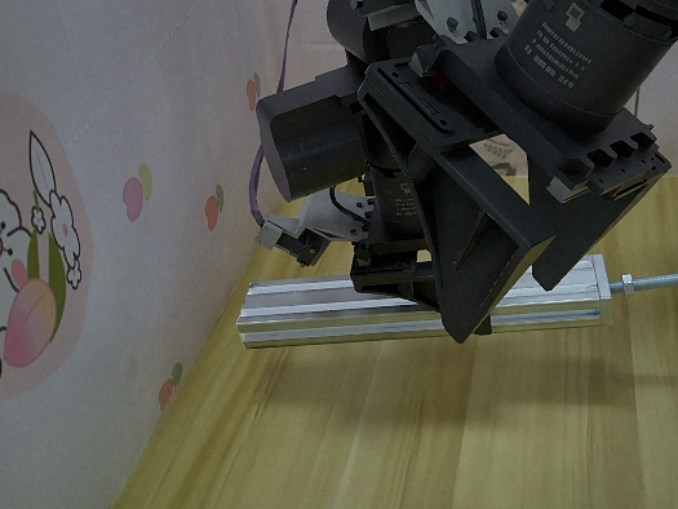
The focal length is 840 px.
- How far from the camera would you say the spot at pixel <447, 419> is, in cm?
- I'd estimate 71.7 centimeters.
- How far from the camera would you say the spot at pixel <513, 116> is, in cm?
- I'd estimate 33.3 centimeters.
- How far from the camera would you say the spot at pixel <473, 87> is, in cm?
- I'd estimate 34.1 centimeters.
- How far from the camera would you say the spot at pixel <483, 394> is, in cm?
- I'd estimate 73.7 centimeters.
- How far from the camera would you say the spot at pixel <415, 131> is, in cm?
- I'd estimate 33.6 centimeters.
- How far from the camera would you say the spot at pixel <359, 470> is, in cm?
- I'd estimate 67.9 centimeters.
